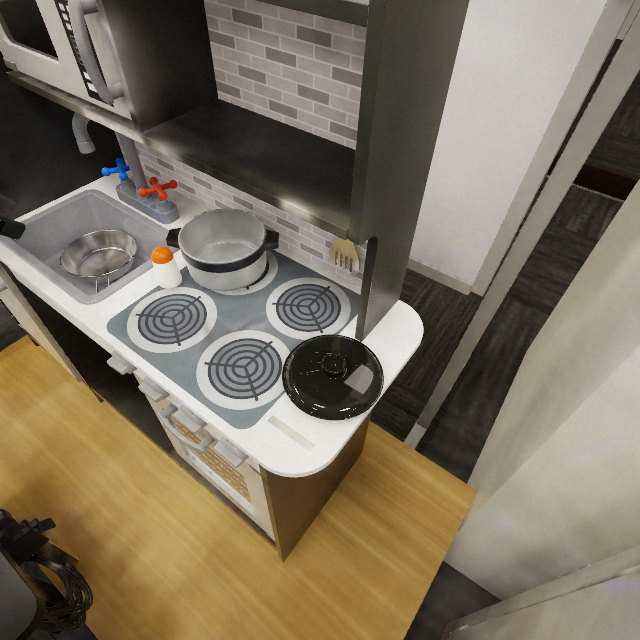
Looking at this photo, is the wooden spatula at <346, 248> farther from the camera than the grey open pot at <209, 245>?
No

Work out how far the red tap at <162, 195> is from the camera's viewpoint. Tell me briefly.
Close to 667 millimetres.

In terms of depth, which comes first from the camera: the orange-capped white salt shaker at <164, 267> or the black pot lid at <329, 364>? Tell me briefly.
The black pot lid is closest.

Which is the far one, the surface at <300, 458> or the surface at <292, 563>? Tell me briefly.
I think the surface at <292, 563>.

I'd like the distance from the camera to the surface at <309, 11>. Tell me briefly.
That's 289 millimetres.

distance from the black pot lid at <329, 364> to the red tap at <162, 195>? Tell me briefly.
Straight line: 391 millimetres.

